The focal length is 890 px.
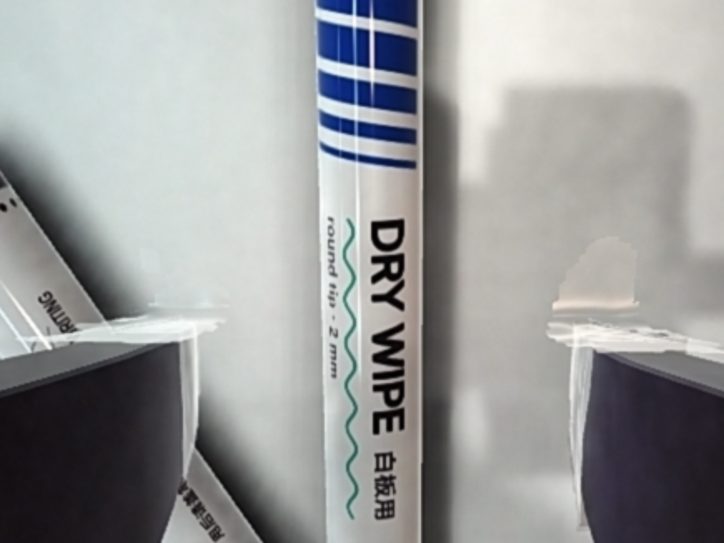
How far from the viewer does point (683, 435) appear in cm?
6.9

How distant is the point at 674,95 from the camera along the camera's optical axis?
0.431ft

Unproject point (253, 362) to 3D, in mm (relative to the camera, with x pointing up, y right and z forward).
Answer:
(-15, -18, 145)

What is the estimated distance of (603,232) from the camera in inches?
5.40

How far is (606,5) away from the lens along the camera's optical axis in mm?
128

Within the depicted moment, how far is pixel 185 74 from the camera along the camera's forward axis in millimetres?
133

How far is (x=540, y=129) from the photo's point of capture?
0.438 feet

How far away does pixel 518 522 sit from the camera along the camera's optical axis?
5.92 inches

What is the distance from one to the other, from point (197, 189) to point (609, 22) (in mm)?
67

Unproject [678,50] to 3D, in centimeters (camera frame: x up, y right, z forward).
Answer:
(3.3, 4.7, 13.0)

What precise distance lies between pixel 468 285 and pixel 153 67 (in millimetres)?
58

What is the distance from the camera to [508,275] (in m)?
0.14

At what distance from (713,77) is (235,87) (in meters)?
0.07

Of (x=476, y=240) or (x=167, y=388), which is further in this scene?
(x=476, y=240)

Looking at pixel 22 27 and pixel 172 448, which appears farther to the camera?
pixel 22 27

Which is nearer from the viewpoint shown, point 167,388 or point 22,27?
point 167,388

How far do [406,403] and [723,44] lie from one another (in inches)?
2.79
